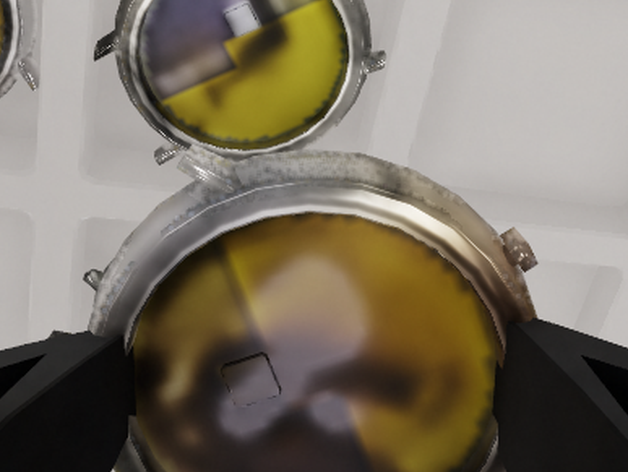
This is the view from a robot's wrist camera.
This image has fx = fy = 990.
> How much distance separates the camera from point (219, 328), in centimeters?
11.9
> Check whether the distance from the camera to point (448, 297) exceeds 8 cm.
Yes
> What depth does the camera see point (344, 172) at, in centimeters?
11.1
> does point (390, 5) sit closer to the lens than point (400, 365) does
No
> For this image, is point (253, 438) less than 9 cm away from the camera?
No
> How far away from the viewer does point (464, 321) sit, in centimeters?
11.9
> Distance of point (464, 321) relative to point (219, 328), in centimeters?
2.9
